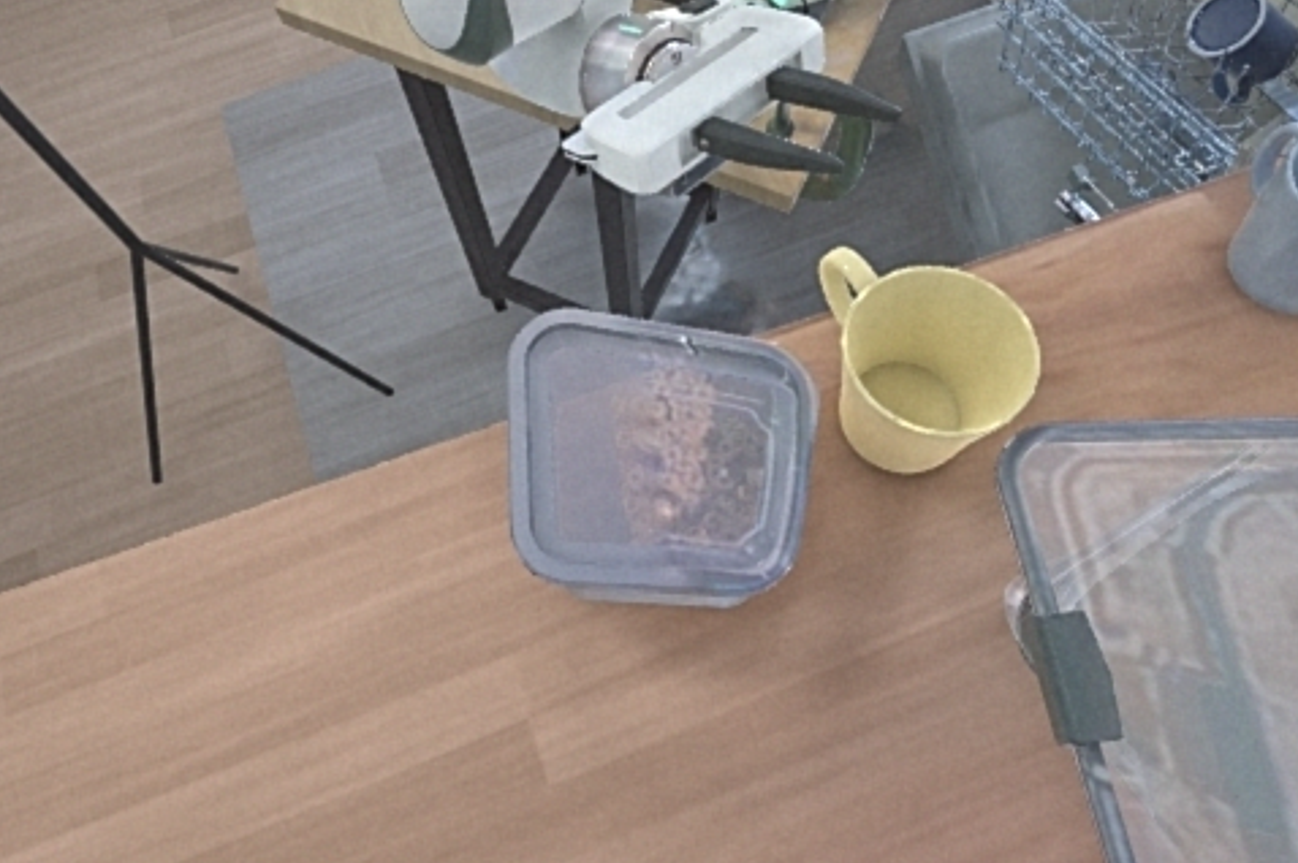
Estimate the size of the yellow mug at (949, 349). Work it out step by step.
Physical size ≈ 11.2 cm
Opposite edges: (842, 365), (1037, 337)
Size in pixels = √((1037 - 842)² + (365 - 337)²) = 197 px
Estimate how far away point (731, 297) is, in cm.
172.8
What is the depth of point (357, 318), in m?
1.773
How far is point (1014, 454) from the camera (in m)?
0.534
